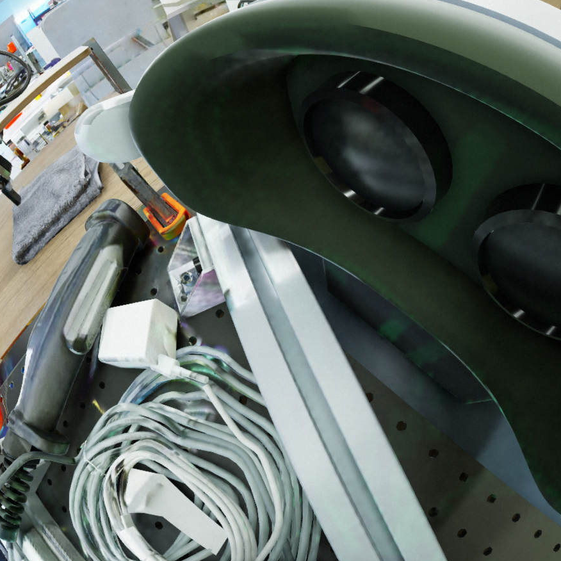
**Question:** Compare the depth of the gray cloth at (56,209) and the spot at (173,384); which is closer to the camera?
**Answer:** I'd say the spot at (173,384).

**Question:** Determine the distance from the spot at (440,203) to the gray cloth at (56,209). Answer in inches.
**Answer:** Around 17.0 inches, point to point.

**Question:** Please determine how far apart the white charger at (126,348) and the spot at (417,552) are. Answer in inches.
**Answer:** I get 7.1 inches.

**Question:** Distance of the spot at (440,203) from the lens? Answer in inches.
**Answer:** Looks like 3.5 inches.

**Question:** What is the depth value of the spot at (70,199)? Answer in inches.
**Answer:** Roughly 13.3 inches.

**Question:** Okay, the spot at (484,242) versus the white charger at (126,348): which one's closer to the camera?
**Answer:** The spot at (484,242) is closest.

